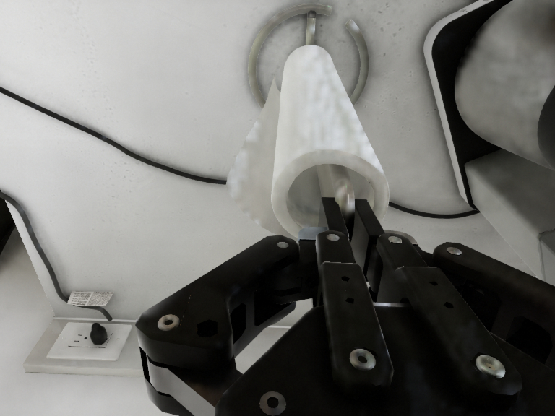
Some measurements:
The z-distance from the camera to the kitchen paper holder at (311, 15) is 38.0 centimetres.
The kitchen paper holder at (311, 15) lies at a distance from point (267, 31) of about 4.9 centimetres.
The camera is separated from point (171, 76) by 43.6 centimetres.
Between point (195, 307) and point (519, 184), the distance is 40.9 centimetres.
